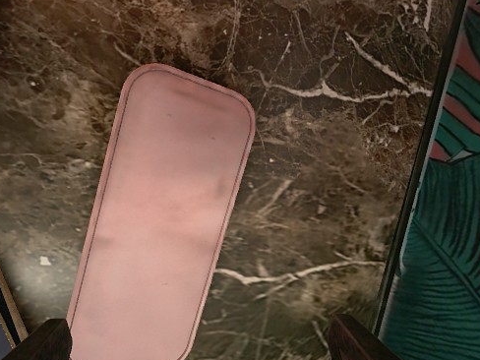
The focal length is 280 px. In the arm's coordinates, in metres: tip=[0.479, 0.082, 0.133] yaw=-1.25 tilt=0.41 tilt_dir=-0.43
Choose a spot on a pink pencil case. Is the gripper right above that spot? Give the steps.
Pink pencil case: at (171, 245)
Spot straight below the gripper: (158, 237)
Error right in the picture ≈ 0.008 m
Error up in the picture ≈ -0.007 m
Picture right, in the arm's axes = (cos(yaw), sin(yaw)) = (cos(-1.25), sin(-1.25)) = (0.315, -0.949)
Picture up, in the arm's axes = (-sin(yaw), cos(yaw)) = (0.949, 0.315)
Move = error right * picture right + error up * picture up = 0.008 * (0.315, -0.949) + (-0.007) * (0.949, 0.315) = (-0.004, -0.010) m
New position = tip + move = (0.479, 0.082) + (-0.004, -0.010) = (0.475, 0.072) m
Length of the move = sqrt((-0.004)^2 + (-0.010)^2) = 0.011 m
Lined up (within 0.02 m)? 0.011 < 0.02, so yes
